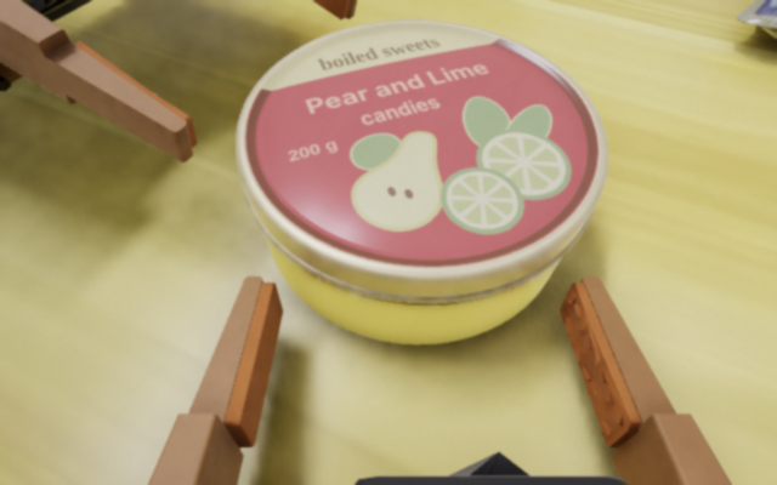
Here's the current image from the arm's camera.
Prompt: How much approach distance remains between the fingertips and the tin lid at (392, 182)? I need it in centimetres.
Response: 1.5 centimetres.

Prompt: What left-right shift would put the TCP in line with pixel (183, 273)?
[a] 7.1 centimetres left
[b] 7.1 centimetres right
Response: a

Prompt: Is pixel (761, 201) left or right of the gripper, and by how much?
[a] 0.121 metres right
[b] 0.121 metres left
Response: a

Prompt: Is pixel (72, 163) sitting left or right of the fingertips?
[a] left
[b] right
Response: a

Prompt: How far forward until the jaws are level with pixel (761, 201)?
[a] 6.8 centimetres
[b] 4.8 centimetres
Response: b

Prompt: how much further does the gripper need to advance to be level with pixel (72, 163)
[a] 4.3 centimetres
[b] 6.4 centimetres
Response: b

